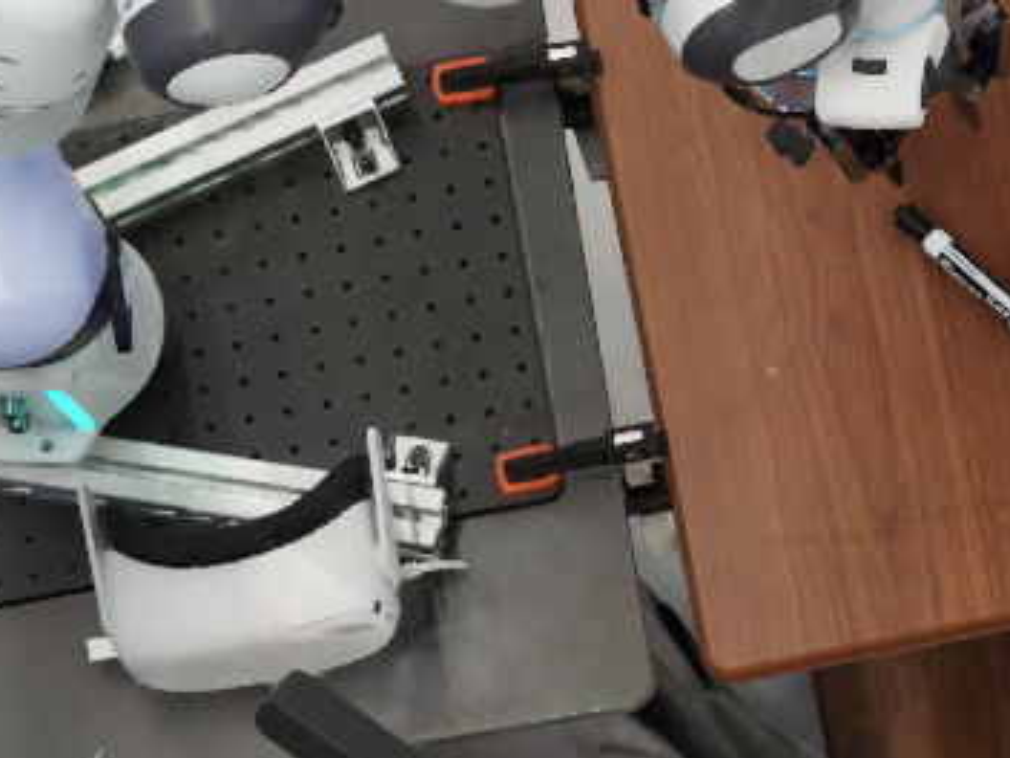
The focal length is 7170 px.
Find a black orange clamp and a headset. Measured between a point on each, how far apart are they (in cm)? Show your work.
Black orange clamp: pixel (635, 483), depth ≈ 462.1 cm
Headset: pixel (291, 572), depth ≈ 441.1 cm
Offset across the image ≈ 21.9 cm
Depth offset = 462.1 - 441.1 = 21.0 cm
Total distance = sqrt(offset across the image^2 + depth offset^2) = sqrt(21.9^2 + 21.0^2) = 30.3 cm
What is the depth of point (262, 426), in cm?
459.4
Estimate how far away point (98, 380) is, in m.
4.50
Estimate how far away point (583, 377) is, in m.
4.60
